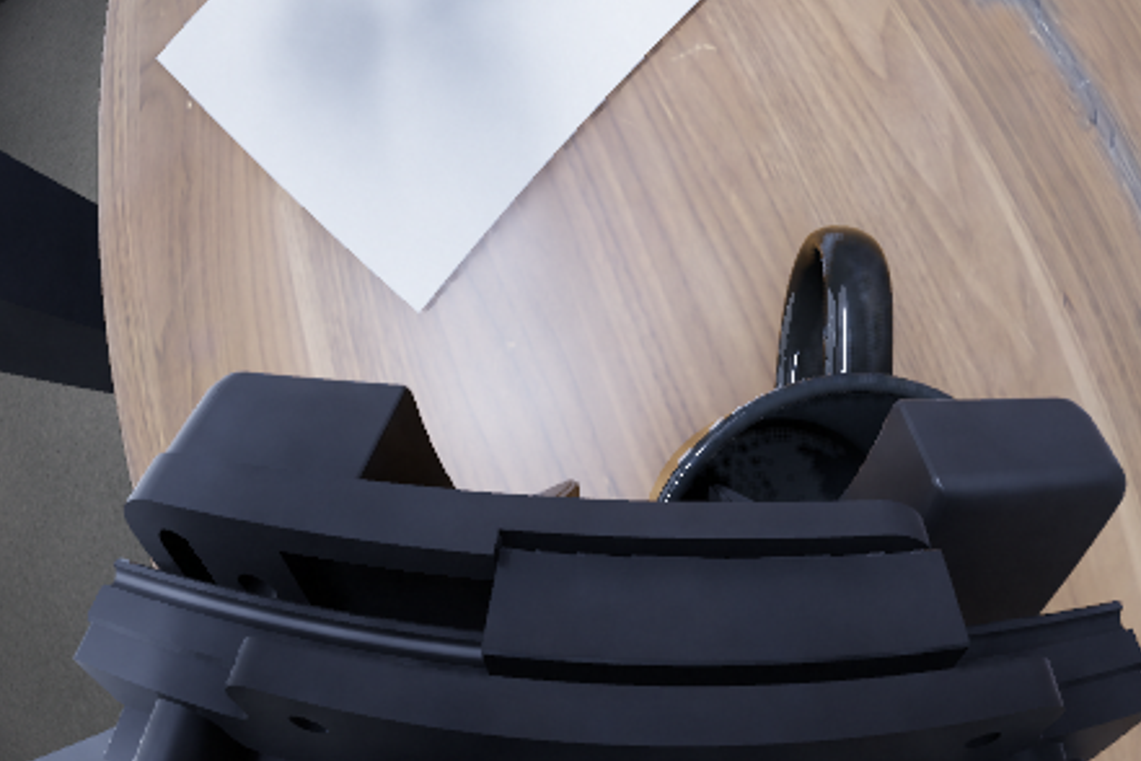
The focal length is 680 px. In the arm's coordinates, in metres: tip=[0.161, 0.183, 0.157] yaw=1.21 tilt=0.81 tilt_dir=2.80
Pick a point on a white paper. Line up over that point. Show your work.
White paper: pixel (464, 14)
Where the gripper would land: (647, 483)
Gap right in the image ≈ -0.087 m
Gap up in the image ≈ 0.190 m
Image right, in the arm's axes = (cos(yaw), sin(yaw)) = (cos(1.21), sin(1.21)) = (0.353, 0.936)
Image up, in the arm's axes = (-sin(yaw), cos(yaw)) = (-0.936, 0.353)
Move = gap right × image right + gap up × image up = -0.087 × (0.353, 0.936) + 0.190 × (-0.936, 0.353) = (-0.209, -0.014) m
Target = tip + move = (0.161, 0.183) + (-0.209, -0.014) = (-0.048, 0.169) m
Distance to move = √((-0.209)² + (-0.014)²) = 0.209 m
Lined up to begin with (within 0.02 m)? 0.209 ≥ 0.02, so no
